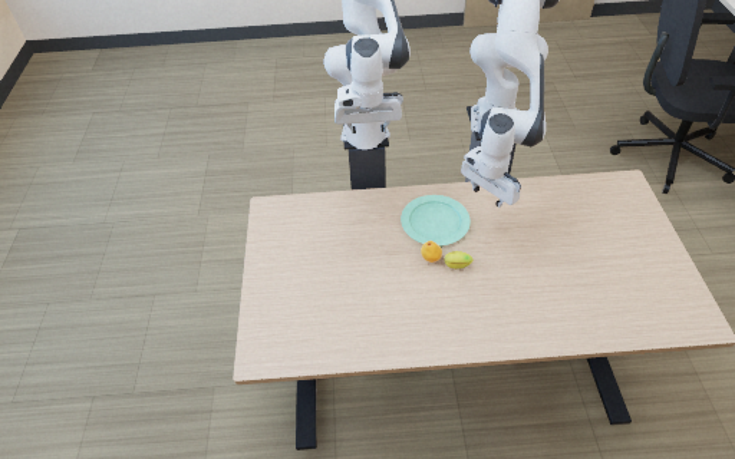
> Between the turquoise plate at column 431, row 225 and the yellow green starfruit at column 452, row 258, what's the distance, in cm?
~20 cm.
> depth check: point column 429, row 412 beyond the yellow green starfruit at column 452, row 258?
Yes.
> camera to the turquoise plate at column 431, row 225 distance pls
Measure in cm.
~203 cm.
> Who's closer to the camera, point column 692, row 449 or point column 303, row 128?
Point column 692, row 449.
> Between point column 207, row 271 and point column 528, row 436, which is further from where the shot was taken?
Point column 207, row 271.
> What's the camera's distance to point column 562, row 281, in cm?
~185 cm.
